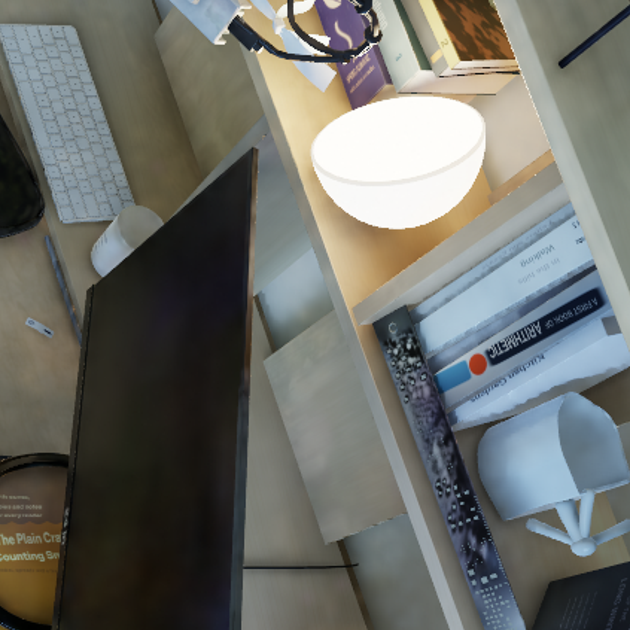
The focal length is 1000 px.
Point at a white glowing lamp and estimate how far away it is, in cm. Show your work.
Position in the image: (389, 160)
Edge pixels: (313, 162), (482, 162)
Size in the image = 482 - 313 = 169 px
Actual size ≈ 14.1 cm
Distance from the camera = focal length × actual size / size in the image = 1000 × 14.1 / 169 = 83.4 cm
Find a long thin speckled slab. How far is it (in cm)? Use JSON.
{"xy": [435, 453], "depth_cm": 84.6}
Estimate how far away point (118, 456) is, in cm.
93.0
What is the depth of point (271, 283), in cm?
139.5
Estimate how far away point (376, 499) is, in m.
1.242
